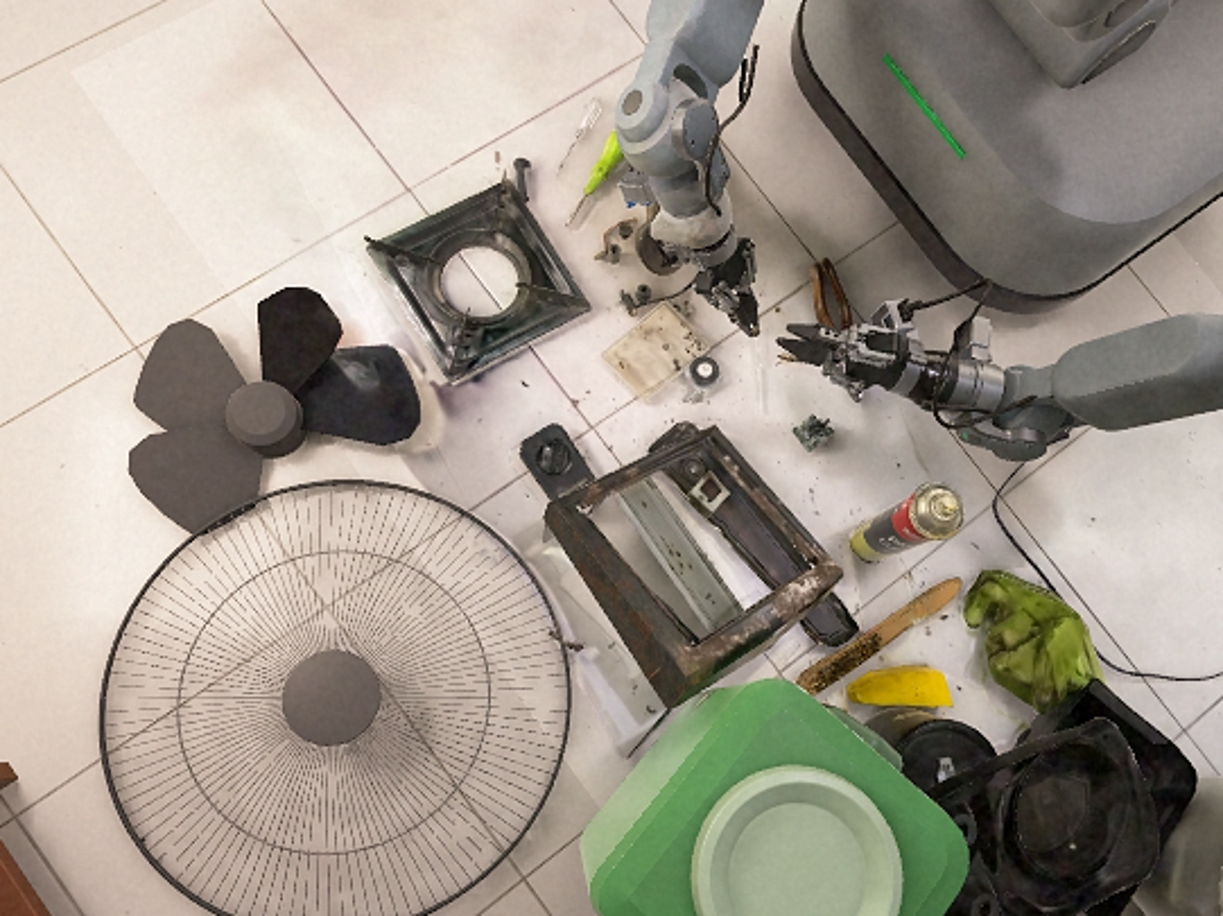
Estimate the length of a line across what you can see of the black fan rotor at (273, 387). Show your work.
Actual size ≈ 30.9 cm
Opposite edges: (129, 451), (368, 346)
Size in pixels = √((368 − 129)² + (451 − 346)²) = 261 px
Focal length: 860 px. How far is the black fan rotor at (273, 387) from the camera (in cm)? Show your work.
Depth = focal length × actual size ÷ size in pixels = 860 × 30.9 ÷ 261 = 101.8 cm
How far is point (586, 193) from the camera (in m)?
1.194
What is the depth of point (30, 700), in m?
1.007
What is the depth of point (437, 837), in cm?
100.5
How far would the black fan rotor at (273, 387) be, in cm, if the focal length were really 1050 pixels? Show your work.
Depth = focal length × actual size ÷ size in pixels = 1050 × 30.9 ÷ 261 = 124.3 cm
